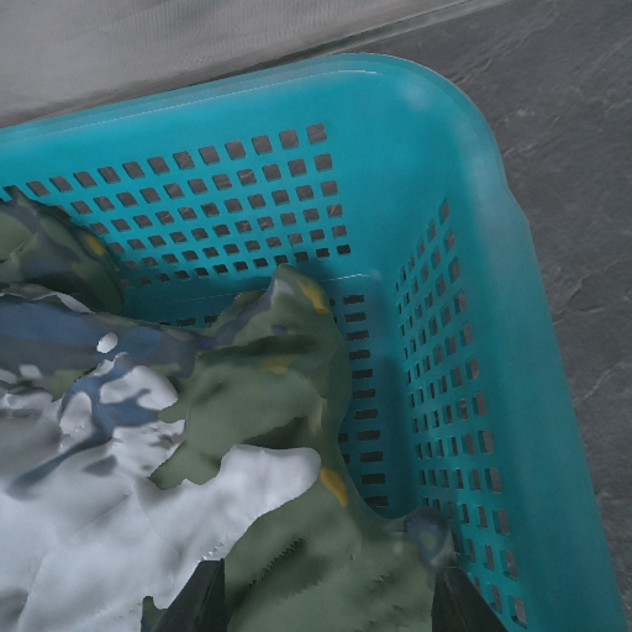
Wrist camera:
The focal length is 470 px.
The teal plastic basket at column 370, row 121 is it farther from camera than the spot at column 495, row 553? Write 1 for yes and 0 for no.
1
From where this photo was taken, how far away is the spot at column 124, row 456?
18.4 cm
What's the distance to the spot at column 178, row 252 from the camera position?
22.8 cm
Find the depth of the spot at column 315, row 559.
15.5 cm
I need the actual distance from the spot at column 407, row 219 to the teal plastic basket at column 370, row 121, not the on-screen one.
4.1 cm
